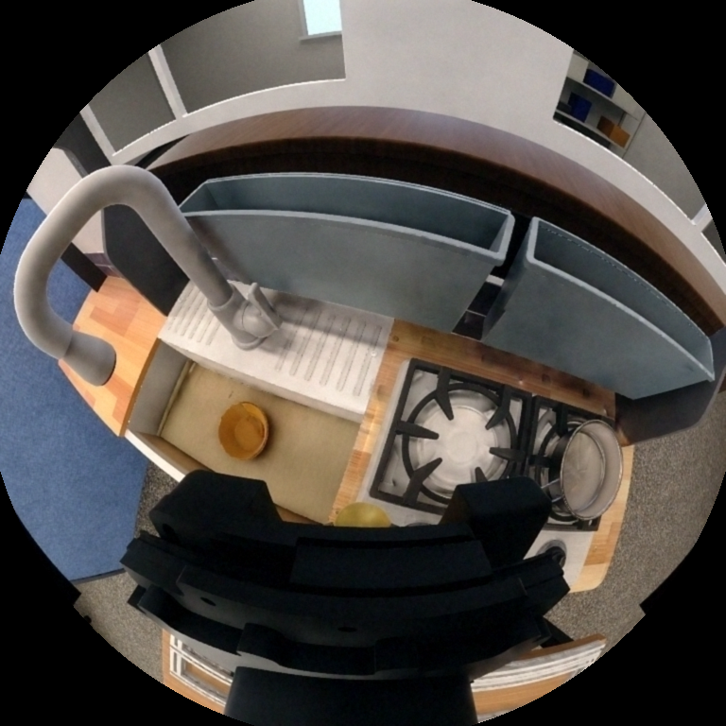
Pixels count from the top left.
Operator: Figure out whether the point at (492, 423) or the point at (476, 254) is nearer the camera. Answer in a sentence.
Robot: Weighing the point at (476, 254) against the point at (492, 423) for camera distance, the nearer is the point at (476, 254).
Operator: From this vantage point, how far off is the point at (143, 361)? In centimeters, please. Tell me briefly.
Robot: From the lens, the point at (143, 361) is about 28.8cm away.
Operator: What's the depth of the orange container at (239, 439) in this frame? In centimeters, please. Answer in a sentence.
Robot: The range from the camera to the orange container at (239, 439) is 33.6cm.
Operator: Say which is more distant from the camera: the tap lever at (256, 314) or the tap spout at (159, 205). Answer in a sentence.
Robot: As for the tap lever at (256, 314) and the tap spout at (159, 205), the farther away is the tap lever.
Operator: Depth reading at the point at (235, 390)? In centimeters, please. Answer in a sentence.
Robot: The distance between the lens and the point at (235, 390) is 37.0cm.
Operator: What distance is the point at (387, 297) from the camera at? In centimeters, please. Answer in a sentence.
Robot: As far as I can tell, the point at (387, 297) is 20.3cm from the camera.
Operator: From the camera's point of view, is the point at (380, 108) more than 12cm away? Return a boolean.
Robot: True
